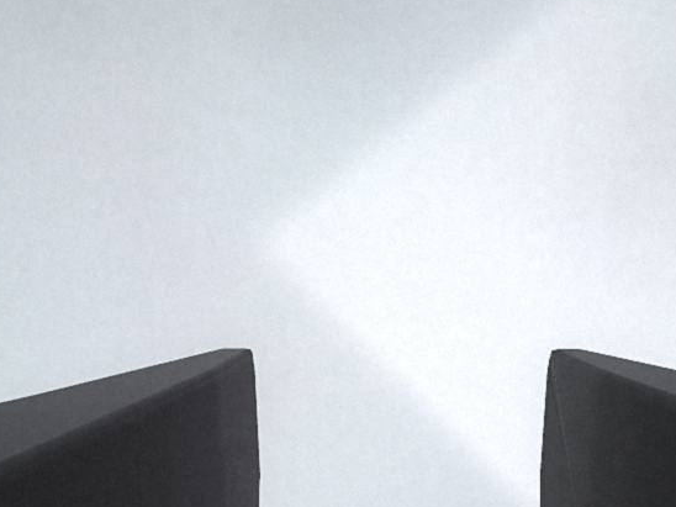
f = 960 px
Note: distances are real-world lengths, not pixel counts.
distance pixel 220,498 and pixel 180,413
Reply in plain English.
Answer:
Roughly 1.2 centimeters.
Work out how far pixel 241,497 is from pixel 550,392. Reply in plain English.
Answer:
My estimate is 2.5 centimeters.
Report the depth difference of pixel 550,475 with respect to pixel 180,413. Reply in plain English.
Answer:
2.4 centimeters farther.
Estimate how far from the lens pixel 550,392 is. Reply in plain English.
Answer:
7.4 centimeters.
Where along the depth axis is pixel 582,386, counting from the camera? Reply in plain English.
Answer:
6.2 centimeters from the camera.
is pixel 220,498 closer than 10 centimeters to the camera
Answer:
Yep.
